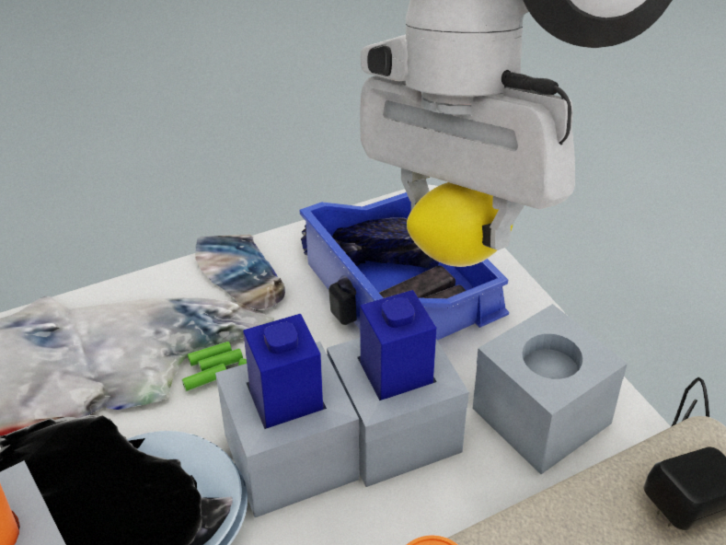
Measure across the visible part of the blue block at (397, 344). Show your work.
Physical size ≈ 8.1 cm
Endpoints: (384, 297), (411, 390)
Apparent size = sqrt((411 - 384)^2 + (390 - 297)^2) = 97 px
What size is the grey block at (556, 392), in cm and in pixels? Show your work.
Physical size ≈ 12.9 cm
Endpoints: (497, 336), (598, 433)
Apparent size = sqrt((598 - 497)^2 + (433 - 336)^2) = 140 px
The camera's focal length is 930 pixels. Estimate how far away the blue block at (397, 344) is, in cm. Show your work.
Depth = focal length * physical size / apparent size = 930 * 8.1 / 97 = 77.7 cm
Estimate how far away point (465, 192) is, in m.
0.73
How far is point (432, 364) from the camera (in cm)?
76.5
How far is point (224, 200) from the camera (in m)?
2.23
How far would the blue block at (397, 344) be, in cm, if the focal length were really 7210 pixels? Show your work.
Depth = focal length * physical size / apparent size = 7210 * 8.1 / 97 = 602.1 cm
